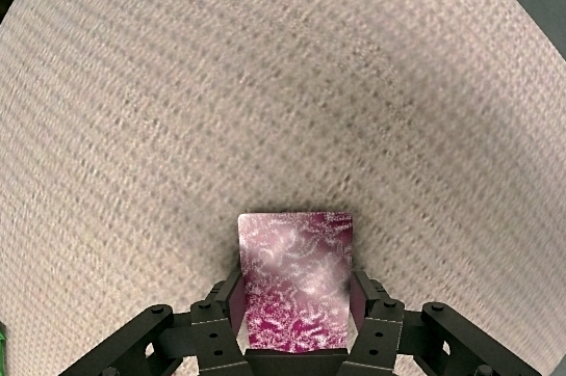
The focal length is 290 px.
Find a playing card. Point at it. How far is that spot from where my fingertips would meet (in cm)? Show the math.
Where the fingertips would meet: pixel (297, 291), depth ≈ 14.9 cm
Playing card: pixel (284, 277), depth ≈ 14.5 cm
Ahead = object depth − fingertip depth = 14.5 − 14.9 = -0.4 cm
Right of the fingertips ≈ -0.7 cm
Down from the fingertips ≈ -0.8 cm
Total distance = √(ahead² + right² + down²) = √((-0.4)² + (-0.7)² + (-0.8)²) = 1.1 cm
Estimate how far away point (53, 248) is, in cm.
14.6
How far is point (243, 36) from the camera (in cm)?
12.6
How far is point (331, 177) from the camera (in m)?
0.147
